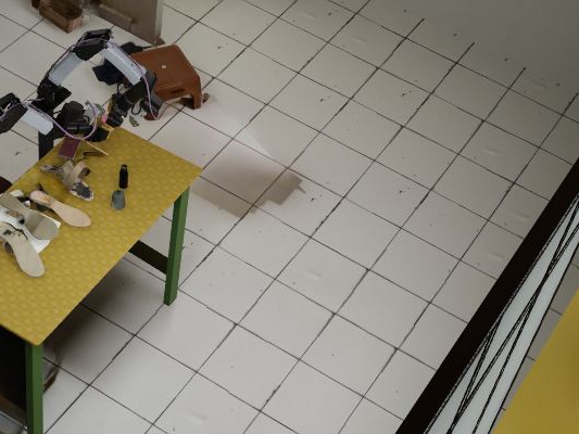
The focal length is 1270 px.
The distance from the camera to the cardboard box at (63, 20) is 20.3 ft.
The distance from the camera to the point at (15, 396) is 14.6 ft.
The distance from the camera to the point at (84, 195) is 14.8 ft.
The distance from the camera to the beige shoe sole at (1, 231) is 14.1 ft.
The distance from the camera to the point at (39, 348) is 13.8 ft.
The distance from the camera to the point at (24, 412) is 14.8 ft.
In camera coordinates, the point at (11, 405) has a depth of 14.9 ft.
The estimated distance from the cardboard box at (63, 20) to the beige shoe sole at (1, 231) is 7.0 ft.
